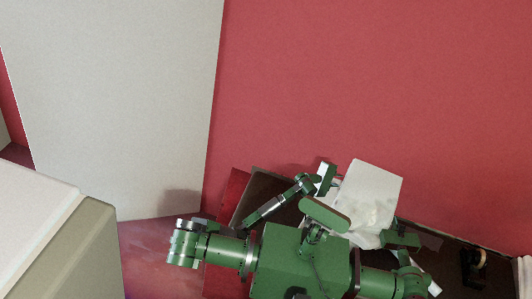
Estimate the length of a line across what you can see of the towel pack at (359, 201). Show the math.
Physical size ~ 25.4 cm
Endpoints: (337, 192), (393, 215)
Size in pixels = sqrt((393 - 337)**2 + (215 - 192)**2) = 61 px
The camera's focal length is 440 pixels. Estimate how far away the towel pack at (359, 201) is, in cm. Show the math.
Distance = focal length * physical size / size in pixels = 440 * 25.4 / 61 = 183.2 cm
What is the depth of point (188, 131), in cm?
222.6
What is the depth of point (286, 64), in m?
1.885
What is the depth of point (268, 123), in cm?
213.2
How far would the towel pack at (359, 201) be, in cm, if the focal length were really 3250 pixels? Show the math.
Distance = focal length * physical size / size in pixels = 3250 * 25.4 / 61 = 1353.3 cm
